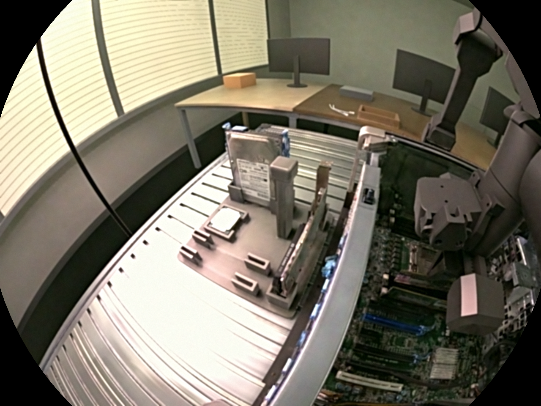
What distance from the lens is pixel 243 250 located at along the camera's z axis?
1.025 ft

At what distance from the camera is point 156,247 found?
1.078 ft

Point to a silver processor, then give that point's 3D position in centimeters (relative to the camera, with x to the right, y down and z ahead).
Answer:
[227, 217], at (-7.7, 2.6, 34.6)

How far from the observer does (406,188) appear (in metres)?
0.280

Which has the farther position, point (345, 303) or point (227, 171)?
point (227, 171)

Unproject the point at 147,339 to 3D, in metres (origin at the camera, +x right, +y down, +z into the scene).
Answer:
(-0.186, 0.207, 0.203)

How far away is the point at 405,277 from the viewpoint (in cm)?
20.1

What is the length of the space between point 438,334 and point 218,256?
0.368 meters

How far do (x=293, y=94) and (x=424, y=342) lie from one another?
5.116ft

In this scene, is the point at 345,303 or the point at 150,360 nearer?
the point at 345,303

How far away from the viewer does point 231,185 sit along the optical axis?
380mm

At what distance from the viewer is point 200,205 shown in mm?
405

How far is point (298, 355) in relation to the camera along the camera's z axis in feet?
0.289

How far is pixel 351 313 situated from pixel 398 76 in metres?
1.744

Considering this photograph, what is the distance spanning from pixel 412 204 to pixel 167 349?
0.473 meters

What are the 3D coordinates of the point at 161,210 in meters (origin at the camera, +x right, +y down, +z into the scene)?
(-0.251, 0.018, 0.401)

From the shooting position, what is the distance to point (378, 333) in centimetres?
17.6

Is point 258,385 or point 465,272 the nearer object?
point 465,272

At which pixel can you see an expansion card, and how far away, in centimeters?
[309,229], 23.5 centimeters
